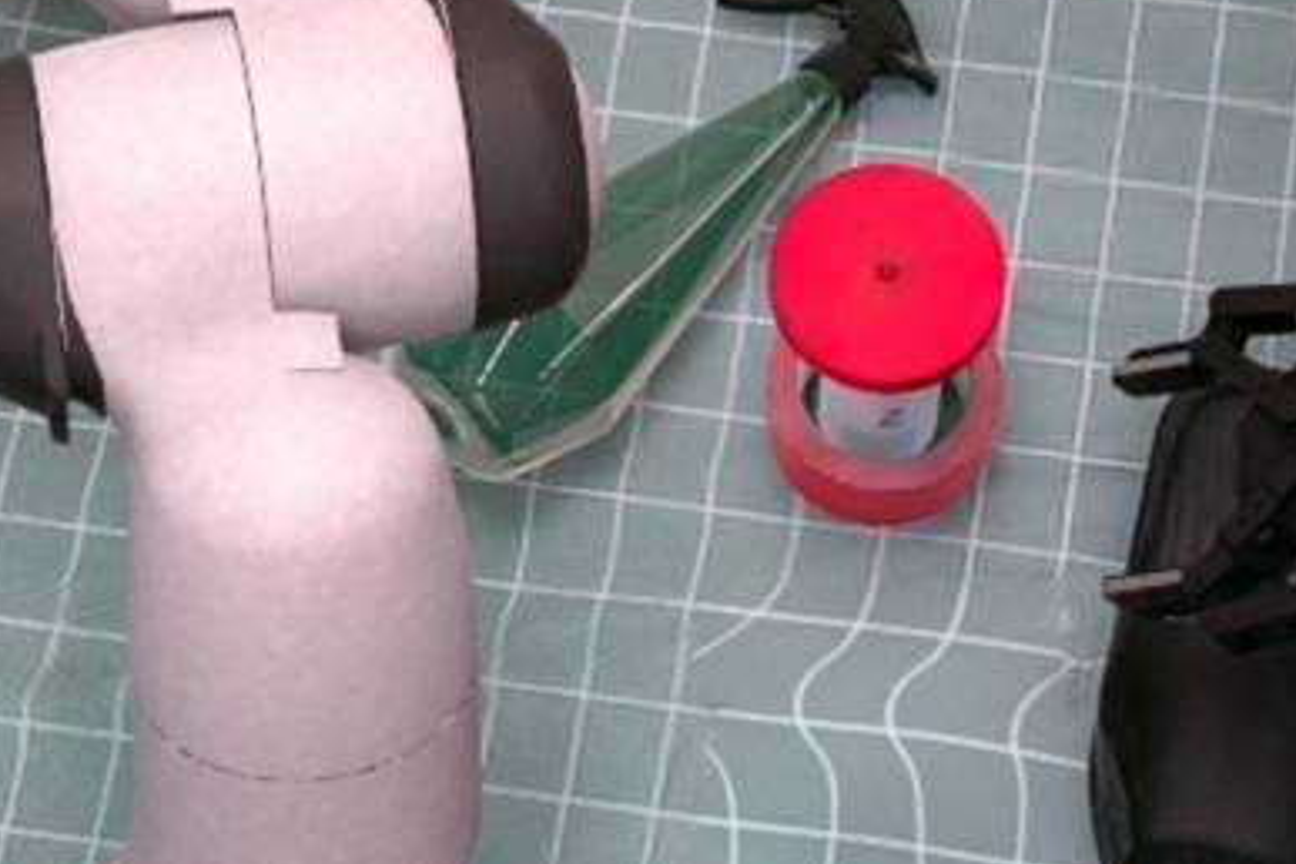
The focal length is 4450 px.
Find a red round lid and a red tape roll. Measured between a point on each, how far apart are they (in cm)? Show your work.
Red round lid: at (905, 303), depth ≈ 181.2 cm
Red tape roll: at (838, 477), depth ≈ 190.8 cm
Gap across the image ≈ 7.7 cm
Depth gap = 190.8 - 181.2 = 9.6 cm
Total distance = sqrt(gap across the image^2 + depth gap^2) = sqrt(7.7^2 + 9.6^2) = 12.3 cm
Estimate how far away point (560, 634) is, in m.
1.939
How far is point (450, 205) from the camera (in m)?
1.343
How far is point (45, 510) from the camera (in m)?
1.979
